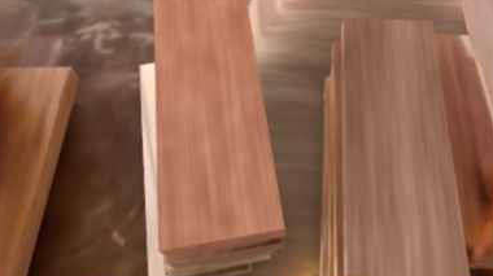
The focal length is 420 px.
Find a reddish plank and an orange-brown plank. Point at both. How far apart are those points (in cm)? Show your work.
Reddish plank: at (217, 80), depth ≈ 29.4 cm
Orange-brown plank: at (13, 121), depth ≈ 36.8 cm
Offset across the image ≈ 19.2 cm
Depth offset = 36.8 - 29.4 = 7.4 cm
Total distance = √(offset across the image² + depth offset²) = √(19.2² + 7.4²) = 20.6 cm
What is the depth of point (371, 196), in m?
0.272
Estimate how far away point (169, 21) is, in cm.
32.1
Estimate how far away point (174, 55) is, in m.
0.305
